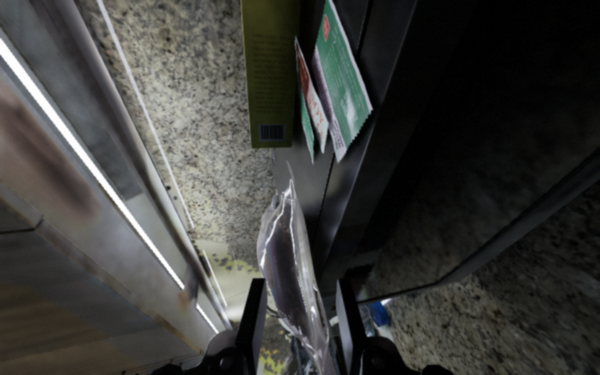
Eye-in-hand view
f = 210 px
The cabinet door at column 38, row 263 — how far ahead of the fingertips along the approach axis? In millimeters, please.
119 millimeters from the fingertips.
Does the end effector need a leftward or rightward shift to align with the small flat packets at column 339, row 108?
Right, that's it.
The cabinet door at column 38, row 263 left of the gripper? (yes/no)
Yes.
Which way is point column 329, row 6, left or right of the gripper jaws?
Right, as far as I can tell.
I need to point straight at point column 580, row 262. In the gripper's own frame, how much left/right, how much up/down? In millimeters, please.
The in-plane displacement from the gripper axis to point column 580, row 262 amounts to 310 millimeters to the right and 62 millimeters down.
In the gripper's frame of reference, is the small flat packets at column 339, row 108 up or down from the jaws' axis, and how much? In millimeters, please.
The gripper's vertical error to the small flat packets at column 339, row 108, expressed in its own frame, is 98 millimeters up.
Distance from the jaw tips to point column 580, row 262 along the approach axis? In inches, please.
Looks like 3.7 inches.
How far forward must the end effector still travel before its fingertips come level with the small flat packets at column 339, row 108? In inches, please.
Around 1.3 inches to go.
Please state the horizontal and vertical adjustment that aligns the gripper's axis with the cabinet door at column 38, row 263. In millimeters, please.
Move 330 millimeters to the left and 85 millimeters down.
